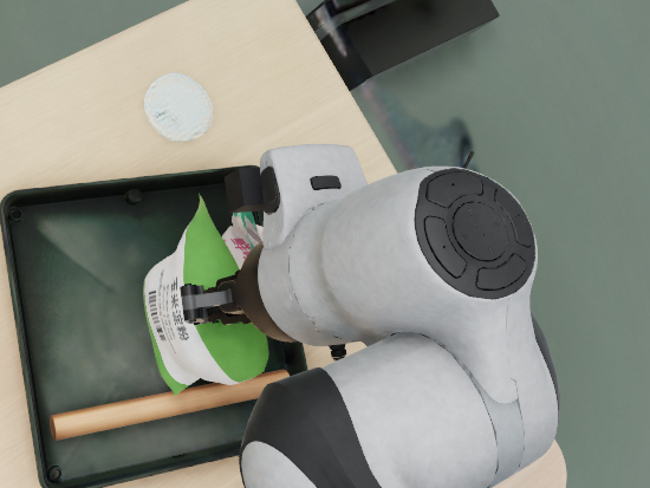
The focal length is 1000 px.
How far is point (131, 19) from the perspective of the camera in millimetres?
1822

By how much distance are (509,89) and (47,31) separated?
1.015m

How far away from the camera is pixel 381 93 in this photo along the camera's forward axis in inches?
80.69

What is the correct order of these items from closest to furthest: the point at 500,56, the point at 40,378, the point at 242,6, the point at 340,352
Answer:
the point at 340,352 < the point at 40,378 < the point at 242,6 < the point at 500,56

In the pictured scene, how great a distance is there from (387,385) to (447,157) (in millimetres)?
1614

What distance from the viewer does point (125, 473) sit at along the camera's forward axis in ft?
3.070

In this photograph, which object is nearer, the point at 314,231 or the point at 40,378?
the point at 314,231

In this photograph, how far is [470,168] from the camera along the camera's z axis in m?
2.119

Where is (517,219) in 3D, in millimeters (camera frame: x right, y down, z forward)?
(97, -13, 521)

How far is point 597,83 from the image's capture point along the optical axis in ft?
7.638

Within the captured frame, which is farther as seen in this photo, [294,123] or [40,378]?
[294,123]

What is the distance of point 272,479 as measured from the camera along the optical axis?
1.642 ft

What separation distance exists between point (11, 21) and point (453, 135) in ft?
3.059

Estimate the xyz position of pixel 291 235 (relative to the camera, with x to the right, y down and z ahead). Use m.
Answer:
(-0.021, -0.005, 0.610)

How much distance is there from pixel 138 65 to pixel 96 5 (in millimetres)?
832

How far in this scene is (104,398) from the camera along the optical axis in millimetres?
952

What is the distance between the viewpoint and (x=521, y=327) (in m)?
0.528
